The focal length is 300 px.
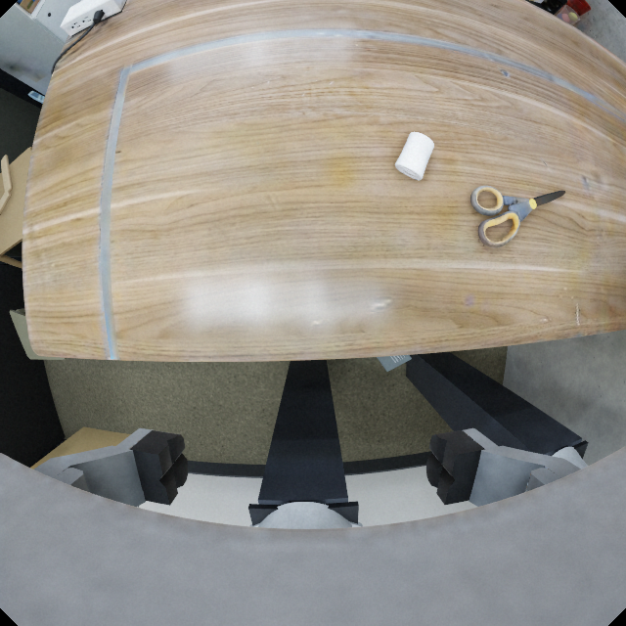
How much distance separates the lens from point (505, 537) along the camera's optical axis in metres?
0.025

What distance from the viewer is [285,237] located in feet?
1.109

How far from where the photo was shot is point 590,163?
1.034 ft

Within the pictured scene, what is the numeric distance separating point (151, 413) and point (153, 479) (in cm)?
153.0

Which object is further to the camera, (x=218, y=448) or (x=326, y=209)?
(x=218, y=448)

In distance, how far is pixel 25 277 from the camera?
0.340 meters

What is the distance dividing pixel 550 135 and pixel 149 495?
606 mm

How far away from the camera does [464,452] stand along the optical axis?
66 millimetres

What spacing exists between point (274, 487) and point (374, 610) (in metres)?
0.484

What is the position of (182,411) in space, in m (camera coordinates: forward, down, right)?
(1.293, 0.478, -0.635)

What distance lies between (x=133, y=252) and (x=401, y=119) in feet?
1.287

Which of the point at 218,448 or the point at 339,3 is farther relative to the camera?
the point at 218,448

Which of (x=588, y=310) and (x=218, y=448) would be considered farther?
(x=218, y=448)

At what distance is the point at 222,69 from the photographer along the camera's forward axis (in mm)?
303

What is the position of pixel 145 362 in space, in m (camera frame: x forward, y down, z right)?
(1.259, 0.238, -0.808)

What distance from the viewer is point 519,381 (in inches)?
44.89

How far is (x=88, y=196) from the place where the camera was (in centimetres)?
32.5

